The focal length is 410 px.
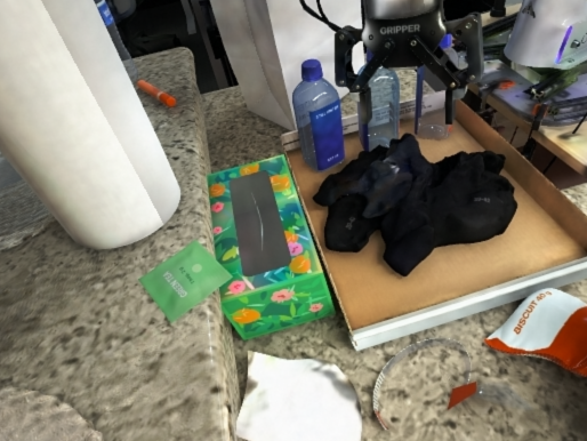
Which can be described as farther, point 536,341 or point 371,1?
point 536,341

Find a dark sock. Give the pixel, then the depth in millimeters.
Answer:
(368, 169), 597 millimeters

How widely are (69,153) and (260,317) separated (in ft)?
0.857

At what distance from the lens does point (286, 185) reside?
0.544 metres

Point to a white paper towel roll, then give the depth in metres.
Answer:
(79, 95), 0.361 metres

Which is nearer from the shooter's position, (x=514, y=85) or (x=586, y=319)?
(x=586, y=319)

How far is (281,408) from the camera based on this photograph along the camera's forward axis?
426 mm

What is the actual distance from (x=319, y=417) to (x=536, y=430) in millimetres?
210

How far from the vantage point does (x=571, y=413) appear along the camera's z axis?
391 mm

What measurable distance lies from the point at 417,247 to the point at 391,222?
0.178 ft

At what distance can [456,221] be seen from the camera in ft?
1.685

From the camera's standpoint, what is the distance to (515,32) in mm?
883

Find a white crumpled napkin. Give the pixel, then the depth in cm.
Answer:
[298,422], 41.7 cm

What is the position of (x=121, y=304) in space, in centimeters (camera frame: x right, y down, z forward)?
(-17.7, 8.7, 42.5)

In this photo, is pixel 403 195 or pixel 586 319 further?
pixel 403 195

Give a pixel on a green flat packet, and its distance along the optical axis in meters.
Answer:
(163, 285), 0.429 meters

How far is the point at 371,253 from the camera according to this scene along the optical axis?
0.557 metres

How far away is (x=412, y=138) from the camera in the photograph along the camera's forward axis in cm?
61.1

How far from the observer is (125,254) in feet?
1.554

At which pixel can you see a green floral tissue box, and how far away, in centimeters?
(279,262), 46.0 centimeters

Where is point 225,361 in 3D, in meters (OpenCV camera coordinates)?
(-0.063, 0.130, 0.378)

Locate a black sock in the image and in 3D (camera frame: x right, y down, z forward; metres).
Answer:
[473, 205], at (0.235, -0.020, 0.521)

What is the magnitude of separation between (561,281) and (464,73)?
274mm
